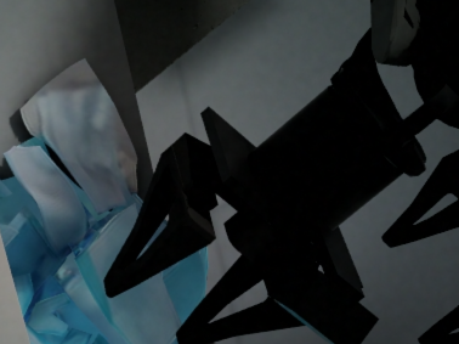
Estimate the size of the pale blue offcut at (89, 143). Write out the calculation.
True size ≈ 8.5 cm
Endpoints: (48, 82), (127, 200)
Size in the image = √((127 − 48)² + (200 − 82)²) = 142 px
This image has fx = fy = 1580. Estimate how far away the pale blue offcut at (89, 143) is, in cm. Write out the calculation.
Depth = focal length × true size / size in the image = 1580 × 8.5 / 142 = 94.6 cm
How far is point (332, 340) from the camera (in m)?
0.726
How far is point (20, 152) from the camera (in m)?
0.896
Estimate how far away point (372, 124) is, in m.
0.754
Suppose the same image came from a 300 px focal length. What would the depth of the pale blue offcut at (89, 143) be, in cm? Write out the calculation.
Depth = focal length × true size / size in the image = 300 × 8.5 / 142 = 18.0 cm
